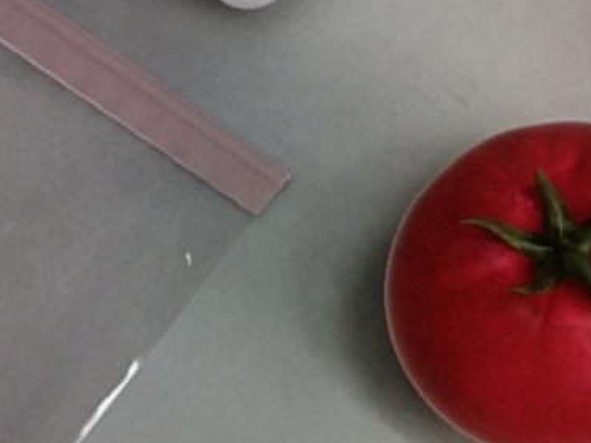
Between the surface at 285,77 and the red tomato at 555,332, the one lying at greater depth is the surface at 285,77.
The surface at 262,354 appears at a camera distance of 529 millimetres.
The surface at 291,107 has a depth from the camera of 552 millimetres.
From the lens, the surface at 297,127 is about 550 millimetres away.
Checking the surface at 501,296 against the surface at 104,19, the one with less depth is the surface at 501,296.
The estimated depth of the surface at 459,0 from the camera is 559 millimetres.
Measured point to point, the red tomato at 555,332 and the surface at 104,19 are 169 millimetres apart.
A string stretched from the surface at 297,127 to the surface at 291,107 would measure 6 millimetres.
